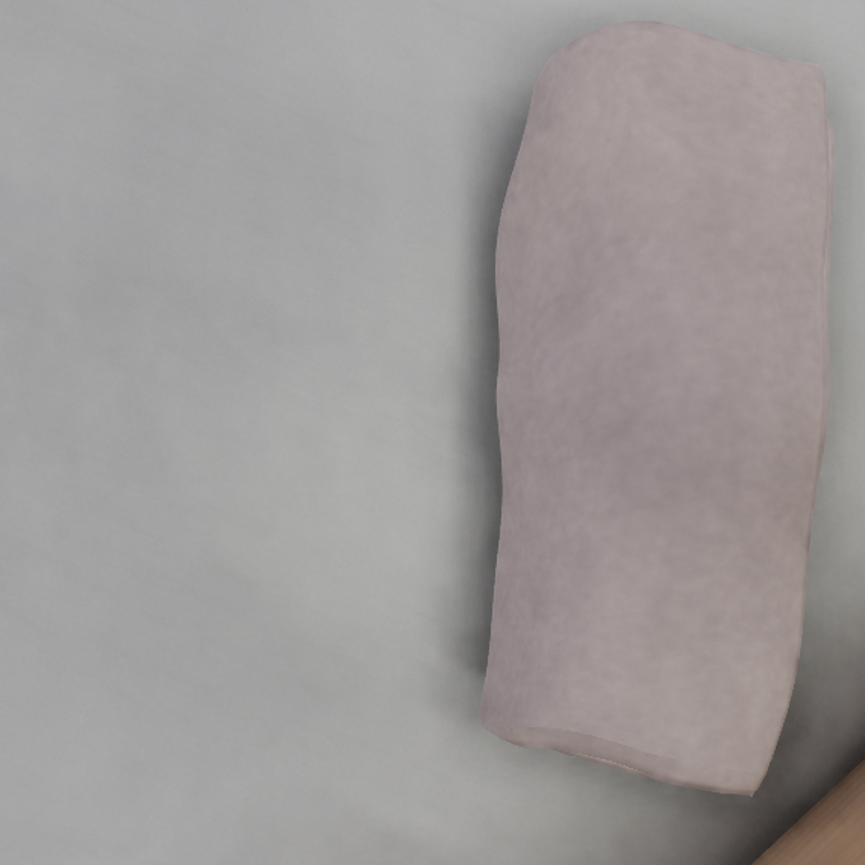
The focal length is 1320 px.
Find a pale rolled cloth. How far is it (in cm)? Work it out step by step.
Location: (641, 146)
Edges: (646, 777), (673, 24)
Apparent size = √((673 - 646)² + (777 - 24)²) = 753 px
True size ≈ 10.0 cm
Distance = focal length · true size / apparent size = 1320 · 10.0 / 753 = 17.5 cm
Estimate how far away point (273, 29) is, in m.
0.217
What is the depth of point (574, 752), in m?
0.172
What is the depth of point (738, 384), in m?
0.168
